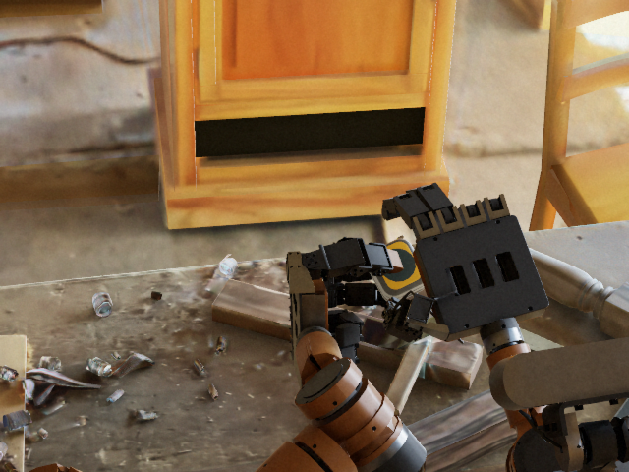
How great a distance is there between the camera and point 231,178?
140.49 inches

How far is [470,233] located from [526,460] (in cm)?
27.1

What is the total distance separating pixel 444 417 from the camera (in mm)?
2174

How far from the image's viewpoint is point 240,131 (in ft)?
11.628

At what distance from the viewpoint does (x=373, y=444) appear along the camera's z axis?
5.887 feet

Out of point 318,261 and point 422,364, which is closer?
point 318,261

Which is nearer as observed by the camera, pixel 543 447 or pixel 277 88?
pixel 543 447

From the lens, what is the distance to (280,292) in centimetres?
239.5

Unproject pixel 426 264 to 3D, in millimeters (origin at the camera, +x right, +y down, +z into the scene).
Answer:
(128, 32, 1927)

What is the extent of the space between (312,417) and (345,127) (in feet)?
6.006

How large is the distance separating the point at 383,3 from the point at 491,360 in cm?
158.6

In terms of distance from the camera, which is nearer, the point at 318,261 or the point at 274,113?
the point at 318,261

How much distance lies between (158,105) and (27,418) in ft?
5.593

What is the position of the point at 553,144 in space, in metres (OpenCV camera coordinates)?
(0.433, -0.166, 3.038)

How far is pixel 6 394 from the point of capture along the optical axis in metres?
2.257

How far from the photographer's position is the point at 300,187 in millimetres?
3597

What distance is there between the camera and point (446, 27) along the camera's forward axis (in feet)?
11.131
